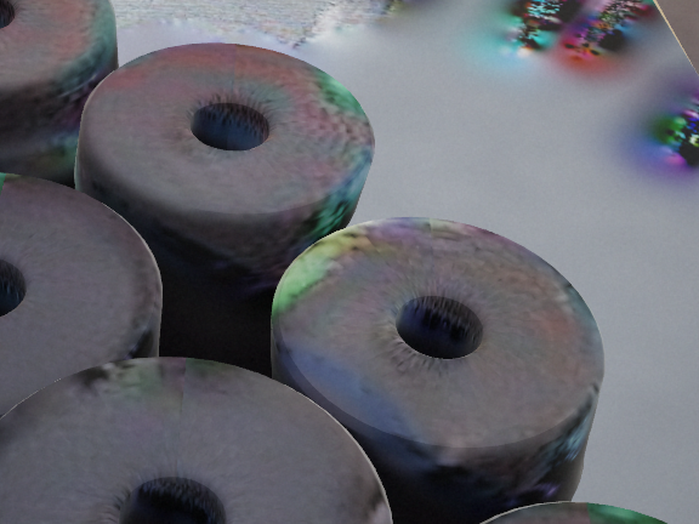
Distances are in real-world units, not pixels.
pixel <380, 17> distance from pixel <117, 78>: 32.4 cm.
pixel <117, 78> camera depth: 28.1 cm.
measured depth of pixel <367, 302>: 25.0 cm.
